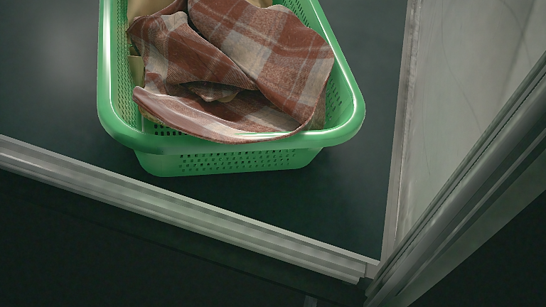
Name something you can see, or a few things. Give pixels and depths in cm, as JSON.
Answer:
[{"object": "red plaid cloth", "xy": [261, 50], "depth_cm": 54.9}]

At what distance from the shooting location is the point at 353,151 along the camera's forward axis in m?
0.566

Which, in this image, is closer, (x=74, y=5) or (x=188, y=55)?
(x=188, y=55)

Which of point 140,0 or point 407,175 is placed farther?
point 407,175

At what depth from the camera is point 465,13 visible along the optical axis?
61.3 centimetres

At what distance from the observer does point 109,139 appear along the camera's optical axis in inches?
20.19

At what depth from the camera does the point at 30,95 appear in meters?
0.533

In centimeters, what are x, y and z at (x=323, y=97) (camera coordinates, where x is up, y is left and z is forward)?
(6.0, -5.4, 48.7)

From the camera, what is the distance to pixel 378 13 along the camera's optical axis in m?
0.791

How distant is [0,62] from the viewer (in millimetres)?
558

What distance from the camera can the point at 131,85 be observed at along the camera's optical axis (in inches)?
21.00

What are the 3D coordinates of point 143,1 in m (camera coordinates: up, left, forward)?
(0.185, 0.157, 0.555)

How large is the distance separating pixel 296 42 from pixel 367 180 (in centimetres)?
18.9

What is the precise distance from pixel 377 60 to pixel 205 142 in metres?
0.394

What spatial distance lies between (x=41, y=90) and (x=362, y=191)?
0.397m

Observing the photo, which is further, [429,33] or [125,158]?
[429,33]

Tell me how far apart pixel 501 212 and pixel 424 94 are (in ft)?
1.254

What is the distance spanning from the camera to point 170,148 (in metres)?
0.398
